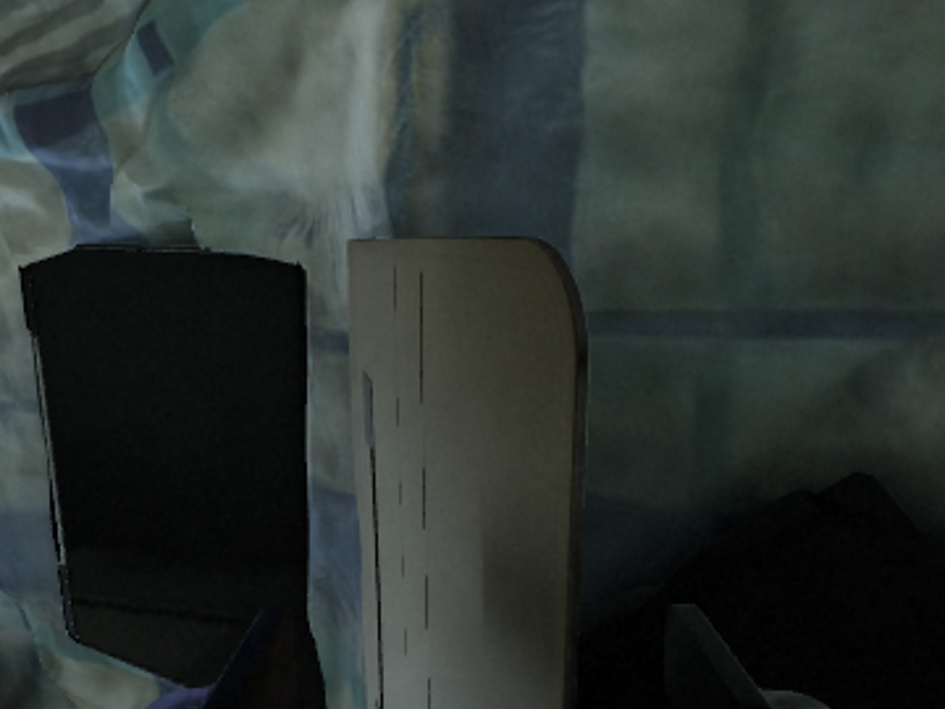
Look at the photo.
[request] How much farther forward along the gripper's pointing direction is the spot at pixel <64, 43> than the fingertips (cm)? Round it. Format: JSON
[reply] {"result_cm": 22}
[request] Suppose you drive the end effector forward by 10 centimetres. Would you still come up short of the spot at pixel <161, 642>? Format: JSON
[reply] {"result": true}
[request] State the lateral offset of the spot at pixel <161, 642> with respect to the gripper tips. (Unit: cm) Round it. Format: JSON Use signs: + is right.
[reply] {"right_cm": -20}
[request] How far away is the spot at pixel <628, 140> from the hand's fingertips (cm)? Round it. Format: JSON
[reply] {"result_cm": 18}
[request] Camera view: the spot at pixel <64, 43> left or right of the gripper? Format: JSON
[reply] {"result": "left"}
